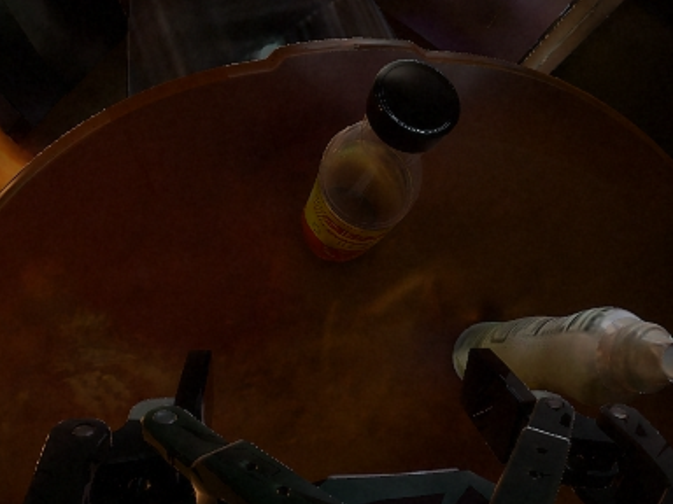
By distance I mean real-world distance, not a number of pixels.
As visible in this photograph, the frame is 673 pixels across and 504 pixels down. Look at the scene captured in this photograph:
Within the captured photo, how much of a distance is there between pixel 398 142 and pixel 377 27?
671 mm

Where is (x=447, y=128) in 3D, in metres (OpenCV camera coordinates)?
(0.043, -0.047, 0.187)

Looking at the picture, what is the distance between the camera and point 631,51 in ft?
2.999

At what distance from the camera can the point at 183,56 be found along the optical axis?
0.710 m

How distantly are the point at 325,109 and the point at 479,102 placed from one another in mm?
141

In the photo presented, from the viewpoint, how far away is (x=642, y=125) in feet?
3.434

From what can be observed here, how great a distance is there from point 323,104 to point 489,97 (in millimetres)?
154

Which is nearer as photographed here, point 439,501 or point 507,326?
point 439,501

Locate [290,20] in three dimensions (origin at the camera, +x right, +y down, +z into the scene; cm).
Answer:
(-6.3, -37.4, 75.4)

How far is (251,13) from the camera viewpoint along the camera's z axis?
0.746 metres

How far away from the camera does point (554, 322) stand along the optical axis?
0.269 metres

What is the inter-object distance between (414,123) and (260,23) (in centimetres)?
65.7

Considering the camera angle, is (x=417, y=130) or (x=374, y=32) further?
(x=374, y=32)

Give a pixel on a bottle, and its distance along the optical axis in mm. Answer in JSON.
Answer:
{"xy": [358, 193], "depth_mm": 247}

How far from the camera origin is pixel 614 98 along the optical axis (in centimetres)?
105.3

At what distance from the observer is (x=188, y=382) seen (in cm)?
12.6

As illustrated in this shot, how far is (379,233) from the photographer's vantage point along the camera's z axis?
29.1cm

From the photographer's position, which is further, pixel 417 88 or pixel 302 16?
pixel 302 16
